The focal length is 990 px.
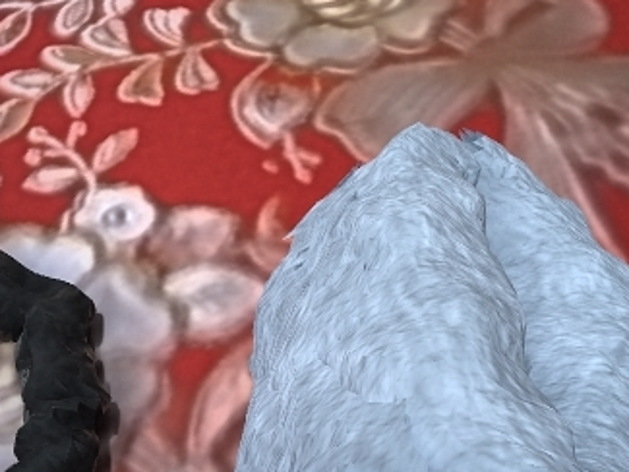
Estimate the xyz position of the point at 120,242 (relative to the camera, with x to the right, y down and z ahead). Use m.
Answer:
(-0.034, 0.001, 0.173)

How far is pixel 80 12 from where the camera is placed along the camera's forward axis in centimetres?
21.0

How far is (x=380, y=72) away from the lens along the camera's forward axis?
0.202 m

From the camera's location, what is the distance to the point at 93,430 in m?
0.146

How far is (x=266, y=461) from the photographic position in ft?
0.314

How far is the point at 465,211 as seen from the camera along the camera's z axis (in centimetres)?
10.7

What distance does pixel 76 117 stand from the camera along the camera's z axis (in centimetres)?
19.1

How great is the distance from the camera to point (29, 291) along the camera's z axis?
15.9cm

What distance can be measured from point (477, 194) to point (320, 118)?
0.281 ft

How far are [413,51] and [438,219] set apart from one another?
113 mm

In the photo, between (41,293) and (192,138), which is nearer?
(41,293)

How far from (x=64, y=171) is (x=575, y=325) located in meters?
0.110

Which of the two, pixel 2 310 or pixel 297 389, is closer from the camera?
pixel 297 389

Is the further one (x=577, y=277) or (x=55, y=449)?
(x=55, y=449)

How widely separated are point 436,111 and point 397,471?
0.418 feet

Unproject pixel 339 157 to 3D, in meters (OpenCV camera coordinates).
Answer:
(0.005, -0.015, 0.187)

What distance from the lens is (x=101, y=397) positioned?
0.147 m

